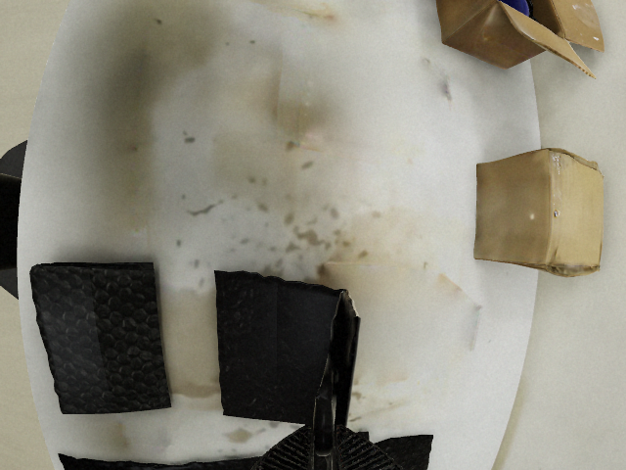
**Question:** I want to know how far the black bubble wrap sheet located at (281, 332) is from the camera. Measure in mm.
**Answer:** 247mm

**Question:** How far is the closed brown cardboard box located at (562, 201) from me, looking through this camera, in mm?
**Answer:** 233mm

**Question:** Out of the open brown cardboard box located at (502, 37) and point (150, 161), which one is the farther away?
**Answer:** the open brown cardboard box located at (502, 37)

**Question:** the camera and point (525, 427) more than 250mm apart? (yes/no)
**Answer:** yes

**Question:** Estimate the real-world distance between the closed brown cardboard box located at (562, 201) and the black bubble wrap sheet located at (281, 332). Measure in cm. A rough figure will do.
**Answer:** 27cm

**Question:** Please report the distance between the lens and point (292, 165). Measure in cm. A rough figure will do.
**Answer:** 27cm

